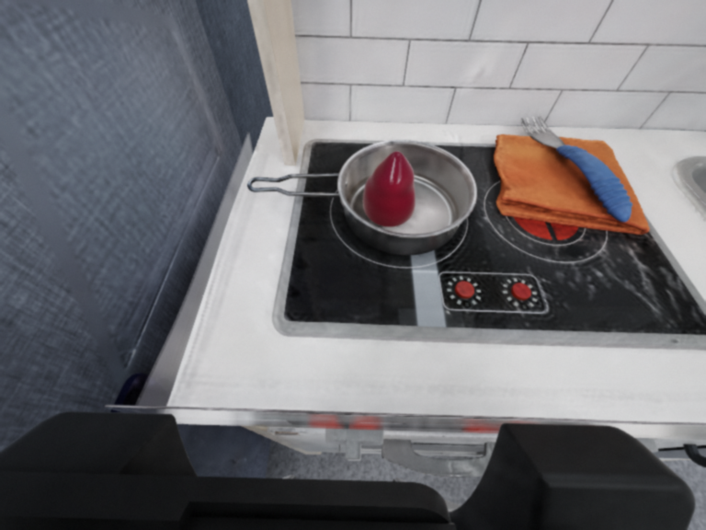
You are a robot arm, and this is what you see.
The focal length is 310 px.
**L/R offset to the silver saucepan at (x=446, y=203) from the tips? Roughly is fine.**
Right: 8 cm

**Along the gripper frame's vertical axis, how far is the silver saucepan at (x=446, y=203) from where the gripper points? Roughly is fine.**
Up: 12 cm

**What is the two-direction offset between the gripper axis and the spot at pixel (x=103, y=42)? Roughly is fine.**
Left: 17 cm; up: 23 cm

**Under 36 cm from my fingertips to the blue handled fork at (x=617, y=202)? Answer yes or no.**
Yes

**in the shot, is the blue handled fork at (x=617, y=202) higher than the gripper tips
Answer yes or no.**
Yes

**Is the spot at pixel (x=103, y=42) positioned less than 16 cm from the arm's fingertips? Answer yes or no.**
No

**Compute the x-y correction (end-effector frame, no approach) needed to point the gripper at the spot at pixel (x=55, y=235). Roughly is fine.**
Left: 17 cm; up: 10 cm

